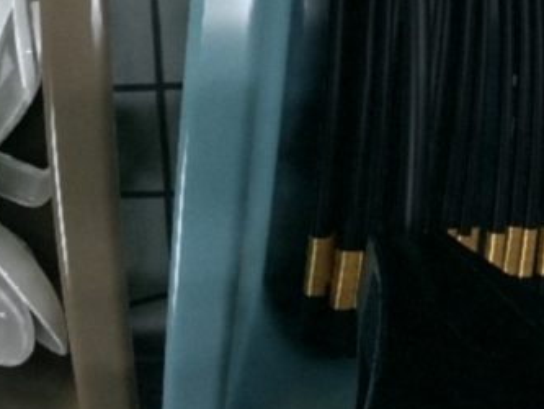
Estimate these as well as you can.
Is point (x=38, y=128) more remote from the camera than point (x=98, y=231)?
Yes.
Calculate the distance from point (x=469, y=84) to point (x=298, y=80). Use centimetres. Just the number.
6.2
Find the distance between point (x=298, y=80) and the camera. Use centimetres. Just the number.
19.0
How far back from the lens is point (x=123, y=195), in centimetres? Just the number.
19.9
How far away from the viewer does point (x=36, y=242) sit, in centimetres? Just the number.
19.5
